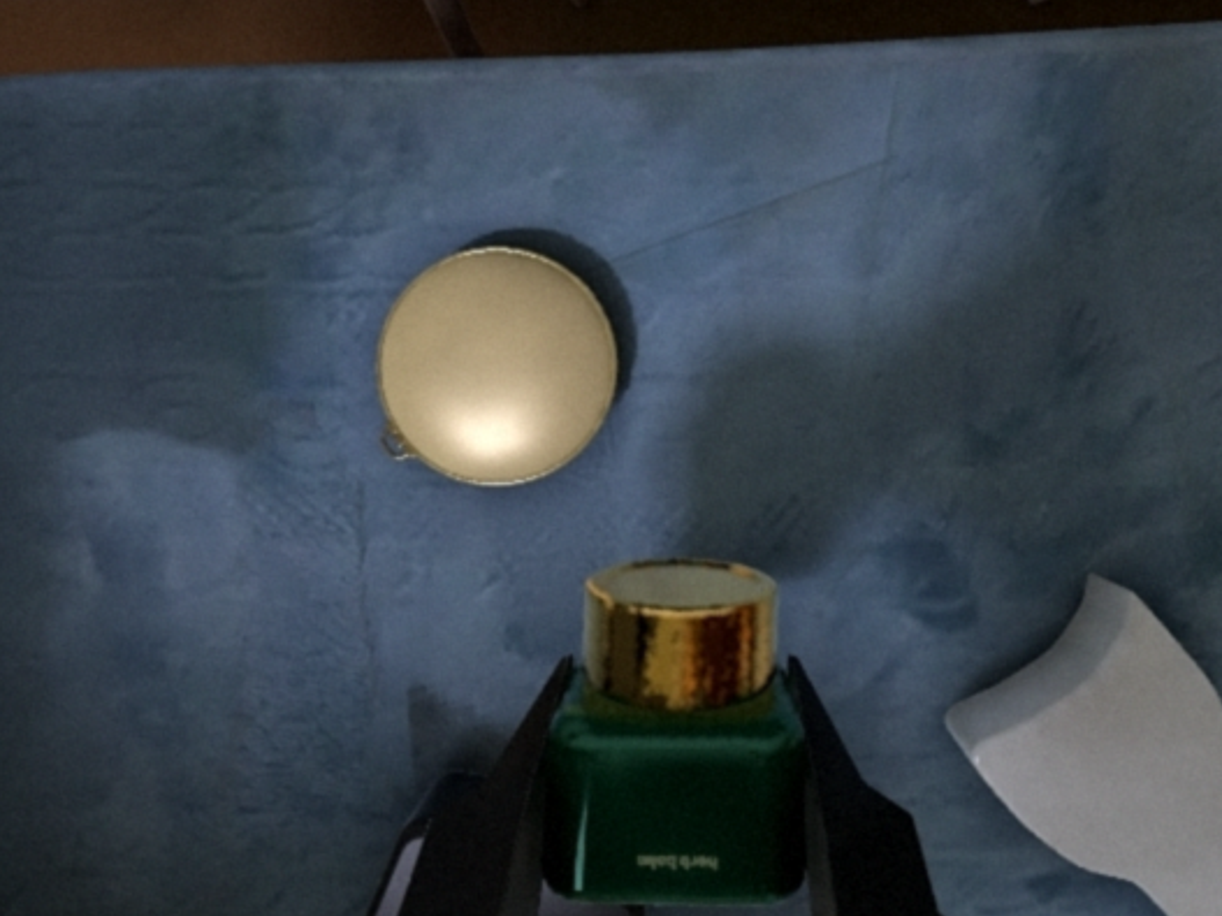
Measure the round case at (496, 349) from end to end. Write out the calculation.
True size ≈ 5.7 cm
Endpoints: (496, 246), (496, 486)
Size in pixels = 486 − 246 = 240 px
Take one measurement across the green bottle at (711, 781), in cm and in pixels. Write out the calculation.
True size ≈ 3.6 cm
Endpoints: (547, 781), (804, 781)
Size in pixels = 804 − 547 = 257 px
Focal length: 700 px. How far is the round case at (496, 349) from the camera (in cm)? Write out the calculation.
Depth = focal length × true size / size in pixels = 700 × 5.7 / 240 = 16.6 cm
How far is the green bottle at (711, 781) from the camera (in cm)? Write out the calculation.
Depth = focal length × true size / size in pixels = 700 × 3.6 / 257 = 9.8 cm
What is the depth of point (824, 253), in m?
0.18
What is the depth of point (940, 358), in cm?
17.9
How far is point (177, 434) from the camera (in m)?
0.18
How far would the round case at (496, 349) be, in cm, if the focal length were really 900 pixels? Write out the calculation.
Depth = focal length × true size / size in pixels = 900 × 5.7 / 240 = 21.4 cm
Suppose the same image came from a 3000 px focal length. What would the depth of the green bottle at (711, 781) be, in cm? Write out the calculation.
Depth = focal length × true size / size in pixels = 3000 × 3.6 / 257 = 42.0 cm
